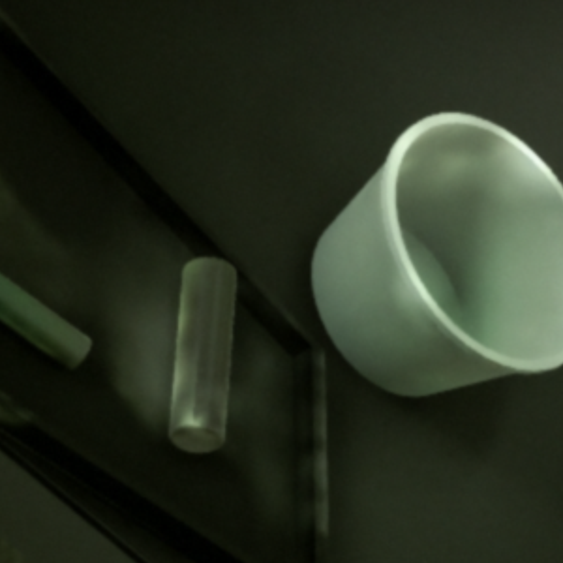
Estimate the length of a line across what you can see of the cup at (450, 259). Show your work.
Physical span: about 6.1 cm
Edge pixels: (423, 120), (474, 382)
Span in pixels = sqrt((474 - 423)^2 + (382 - 120)^2) = 267 px
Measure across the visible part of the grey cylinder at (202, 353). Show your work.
Physical span: about 1.2 cm
Edge pixels: (176, 352), (230, 356)
Span in pixels = sqrt((230 - 176)^2 + (356 - 352)^2) = 54 px
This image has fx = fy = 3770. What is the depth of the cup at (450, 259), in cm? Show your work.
Distance from the camera = focal length * physical span / span in pixels = 3770 * 6.1 / 267 = 86.1 cm
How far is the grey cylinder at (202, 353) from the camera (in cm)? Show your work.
Distance from the camera = focal length * physical span / span in pixels = 3770 * 1.2 / 54 = 83.8 cm
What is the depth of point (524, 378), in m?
0.91
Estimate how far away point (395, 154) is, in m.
0.85
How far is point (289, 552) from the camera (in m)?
0.83
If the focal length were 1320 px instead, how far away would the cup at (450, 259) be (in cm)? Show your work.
Distance from the camera = focal length * physical span / span in pixels = 1320 * 6.1 / 267 = 30.2 cm
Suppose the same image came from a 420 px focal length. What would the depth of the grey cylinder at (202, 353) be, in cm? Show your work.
Distance from the camera = focal length * physical span / span in pixels = 420 * 1.2 / 54 = 9.3 cm
